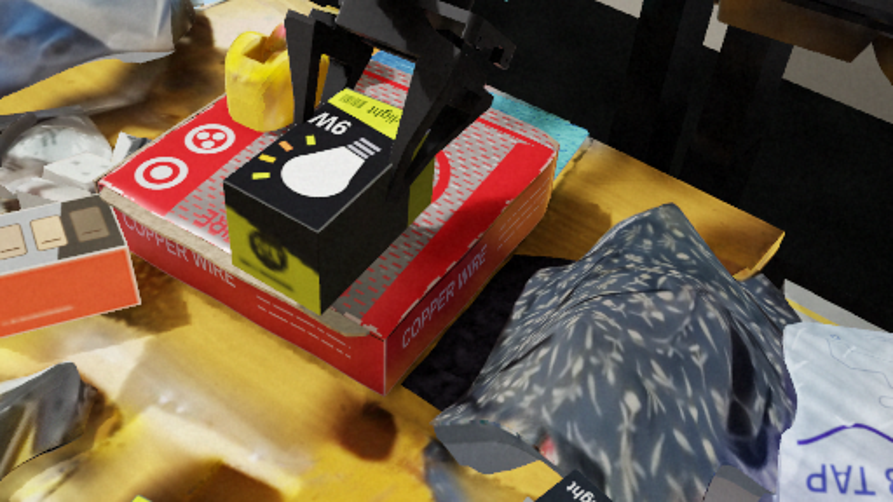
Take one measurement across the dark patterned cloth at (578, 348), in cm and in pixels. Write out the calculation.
Physical size ~ 20.1 cm
Endpoints: (439, 340), (784, 360)
Size in the image = sqrt((784 - 439)**2 + (360 - 340)**2) = 346 px
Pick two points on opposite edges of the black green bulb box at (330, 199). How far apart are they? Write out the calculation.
Physical size ~ 8.1 cm
Endpoints: (273, 143), (383, 251)
Size in the image = sqrt((383 - 273)**2 + (251 - 143)**2) = 154 px
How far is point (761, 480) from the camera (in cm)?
47.1
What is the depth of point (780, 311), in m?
0.605
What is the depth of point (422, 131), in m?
0.453
